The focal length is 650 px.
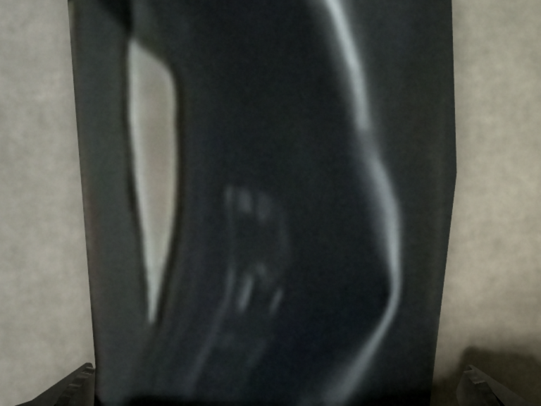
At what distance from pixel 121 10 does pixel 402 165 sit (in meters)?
0.084

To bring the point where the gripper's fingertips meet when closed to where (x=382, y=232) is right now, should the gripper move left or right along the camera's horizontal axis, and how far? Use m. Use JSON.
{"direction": "right", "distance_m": 0.028}

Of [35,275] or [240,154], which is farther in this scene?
[35,275]

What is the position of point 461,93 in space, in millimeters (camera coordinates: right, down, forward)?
(57, -33, 195)

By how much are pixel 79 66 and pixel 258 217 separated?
59 mm

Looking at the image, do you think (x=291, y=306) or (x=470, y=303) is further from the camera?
(x=470, y=303)

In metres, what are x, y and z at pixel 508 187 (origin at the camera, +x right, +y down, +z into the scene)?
(0.072, -0.005, 0.197)

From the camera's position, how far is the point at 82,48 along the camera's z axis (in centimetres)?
16.3

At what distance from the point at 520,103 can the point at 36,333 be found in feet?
0.525

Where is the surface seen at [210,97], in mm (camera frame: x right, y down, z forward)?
(-16, -27, 170)

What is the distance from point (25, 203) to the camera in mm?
191

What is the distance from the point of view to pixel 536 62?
0.196 meters

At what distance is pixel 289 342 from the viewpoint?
0.174 metres

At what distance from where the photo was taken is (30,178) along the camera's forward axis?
0.191m

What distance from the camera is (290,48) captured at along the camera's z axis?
17.1 cm

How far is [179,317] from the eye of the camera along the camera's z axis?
0.545 ft

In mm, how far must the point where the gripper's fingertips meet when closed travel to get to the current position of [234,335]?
26

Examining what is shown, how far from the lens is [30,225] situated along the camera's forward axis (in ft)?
0.628

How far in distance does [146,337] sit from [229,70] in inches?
2.82

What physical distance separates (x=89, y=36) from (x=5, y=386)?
106mm

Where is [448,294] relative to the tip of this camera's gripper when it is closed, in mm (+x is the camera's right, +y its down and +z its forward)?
(52, -16, 7)

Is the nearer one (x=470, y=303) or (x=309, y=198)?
(x=309, y=198)

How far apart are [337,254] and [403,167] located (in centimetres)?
3.0

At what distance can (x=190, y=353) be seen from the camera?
168 mm
